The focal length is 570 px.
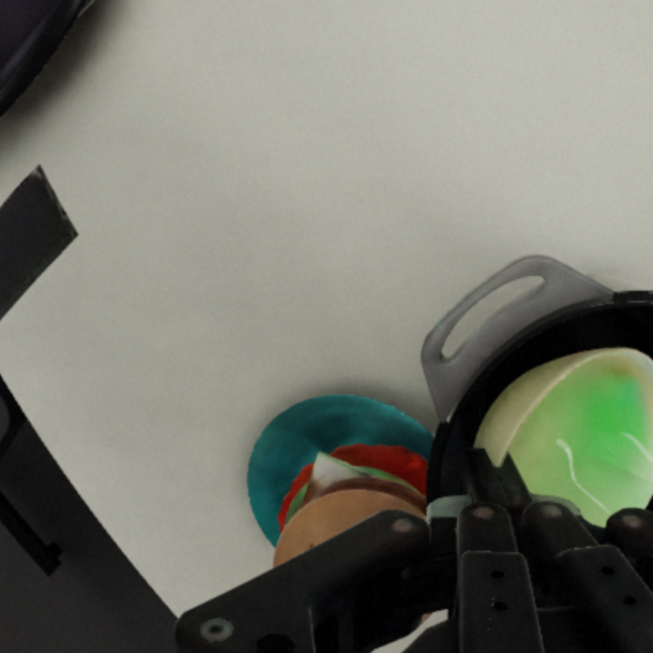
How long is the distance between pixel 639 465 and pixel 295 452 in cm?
15.0

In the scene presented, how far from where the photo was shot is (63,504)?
1359mm

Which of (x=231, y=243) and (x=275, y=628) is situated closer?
(x=275, y=628)

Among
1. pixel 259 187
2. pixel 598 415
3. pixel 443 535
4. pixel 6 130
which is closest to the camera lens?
pixel 443 535

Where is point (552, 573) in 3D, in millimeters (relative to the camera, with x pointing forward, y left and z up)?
(96, -43, -47)

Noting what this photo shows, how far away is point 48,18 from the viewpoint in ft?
0.76

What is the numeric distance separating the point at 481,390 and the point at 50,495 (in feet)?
4.76

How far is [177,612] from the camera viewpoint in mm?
309

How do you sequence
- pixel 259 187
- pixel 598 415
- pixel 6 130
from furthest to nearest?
pixel 6 130 > pixel 259 187 > pixel 598 415

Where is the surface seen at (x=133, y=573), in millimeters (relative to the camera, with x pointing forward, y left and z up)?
(1341, 507, -636)

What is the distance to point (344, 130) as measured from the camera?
0.23 meters

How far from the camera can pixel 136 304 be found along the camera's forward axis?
27.4cm

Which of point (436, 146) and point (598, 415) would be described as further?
point (436, 146)

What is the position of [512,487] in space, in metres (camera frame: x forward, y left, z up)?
(0.132, -0.046, -0.039)

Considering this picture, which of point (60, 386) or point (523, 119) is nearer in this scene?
point (523, 119)

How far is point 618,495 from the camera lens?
0.602 feet

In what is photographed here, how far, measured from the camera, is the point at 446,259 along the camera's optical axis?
0.764ft

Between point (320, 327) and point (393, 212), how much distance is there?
60 mm

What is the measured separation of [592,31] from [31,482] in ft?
5.20

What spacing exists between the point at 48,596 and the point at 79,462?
154.2cm

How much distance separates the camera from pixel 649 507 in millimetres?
207

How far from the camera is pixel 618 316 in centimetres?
21.4

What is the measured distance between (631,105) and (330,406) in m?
0.18
